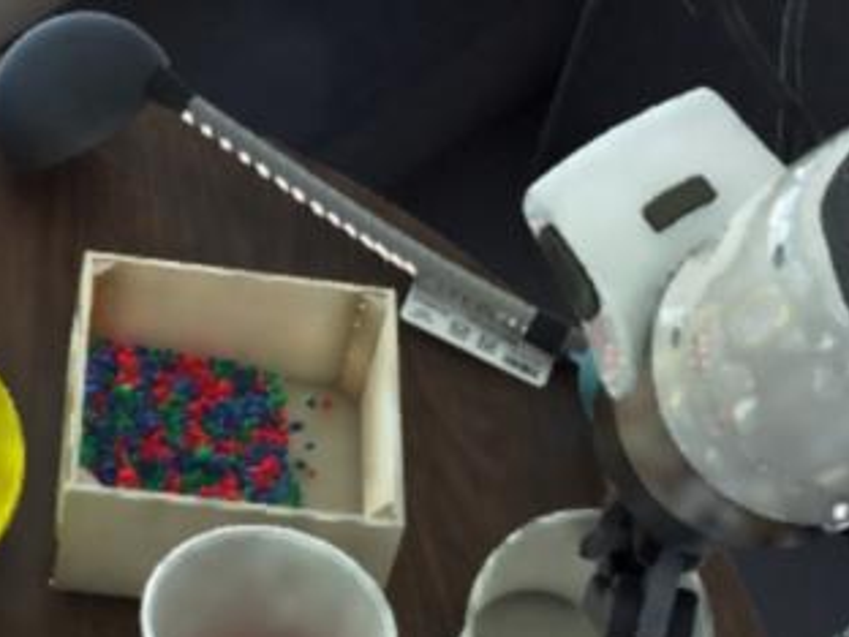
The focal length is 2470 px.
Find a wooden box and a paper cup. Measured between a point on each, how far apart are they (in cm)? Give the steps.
Wooden box: at (357, 322), depth: about 104.7 cm
Paper cup: at (219, 613), depth: about 89.7 cm
Gap across the image: about 13.1 cm
Depth gap = 104.7 - 89.7 = 15.0 cm
Distance = sqrt(gap across the image^2 + depth gap^2) = sqrt(13.1^2 + 15.0^2) = 19.9 cm
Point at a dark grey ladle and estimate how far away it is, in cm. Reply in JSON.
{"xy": [53, 85], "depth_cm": 108.5}
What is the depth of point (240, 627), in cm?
90.5
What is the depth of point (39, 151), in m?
1.094
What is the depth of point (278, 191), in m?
1.159
